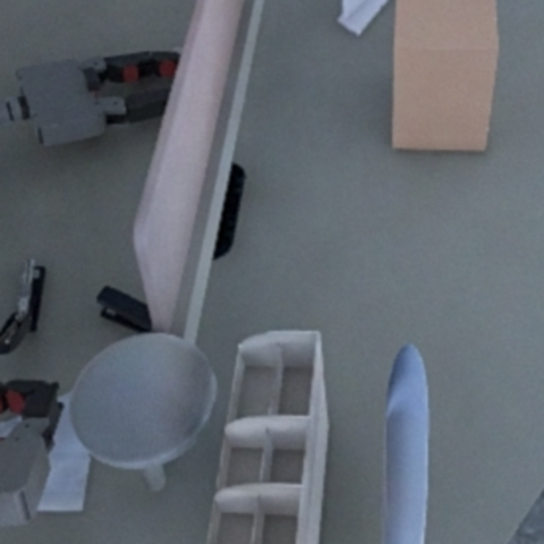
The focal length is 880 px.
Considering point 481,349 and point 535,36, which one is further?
point 535,36

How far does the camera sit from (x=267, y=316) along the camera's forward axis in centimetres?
137.2

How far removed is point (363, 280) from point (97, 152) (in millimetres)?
561

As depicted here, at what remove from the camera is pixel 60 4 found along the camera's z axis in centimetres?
189.2

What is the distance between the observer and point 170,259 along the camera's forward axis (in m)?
1.184

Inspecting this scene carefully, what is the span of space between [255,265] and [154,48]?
597mm

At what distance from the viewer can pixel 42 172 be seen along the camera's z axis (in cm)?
160.1

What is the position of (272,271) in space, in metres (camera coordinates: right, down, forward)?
(0.003, -0.002, 1.422)

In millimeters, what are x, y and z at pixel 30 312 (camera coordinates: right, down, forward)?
(-365, 60, 1387)

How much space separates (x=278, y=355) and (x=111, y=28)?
39.83 inches

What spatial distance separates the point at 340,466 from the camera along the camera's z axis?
1215 mm

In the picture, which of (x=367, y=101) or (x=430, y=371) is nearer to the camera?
(x=430, y=371)

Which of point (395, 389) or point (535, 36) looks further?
point (535, 36)

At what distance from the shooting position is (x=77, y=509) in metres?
1.219

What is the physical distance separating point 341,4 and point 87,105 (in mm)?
550

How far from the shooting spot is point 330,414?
126.2 cm

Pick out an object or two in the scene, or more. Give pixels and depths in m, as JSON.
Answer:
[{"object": "dark stapler", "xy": [16, 322], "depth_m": 1.385}, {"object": "carton", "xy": [438, 111], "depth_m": 1.469}]

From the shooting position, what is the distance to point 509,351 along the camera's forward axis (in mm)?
1290
